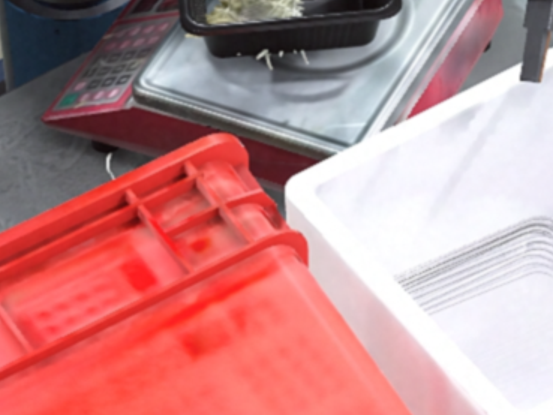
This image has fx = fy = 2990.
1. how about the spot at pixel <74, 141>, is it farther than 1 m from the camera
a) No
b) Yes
b
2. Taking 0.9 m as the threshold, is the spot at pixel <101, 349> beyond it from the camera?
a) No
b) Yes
b
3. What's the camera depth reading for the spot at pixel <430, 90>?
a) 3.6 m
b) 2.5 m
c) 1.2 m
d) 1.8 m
b
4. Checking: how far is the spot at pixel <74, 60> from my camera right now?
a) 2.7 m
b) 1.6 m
a
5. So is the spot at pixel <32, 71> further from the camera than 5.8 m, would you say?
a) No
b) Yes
a
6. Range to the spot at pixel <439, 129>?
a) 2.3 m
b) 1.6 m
a
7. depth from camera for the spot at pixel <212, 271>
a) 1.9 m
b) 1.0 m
a
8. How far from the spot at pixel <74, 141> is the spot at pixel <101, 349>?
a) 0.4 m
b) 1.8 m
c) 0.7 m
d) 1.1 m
c
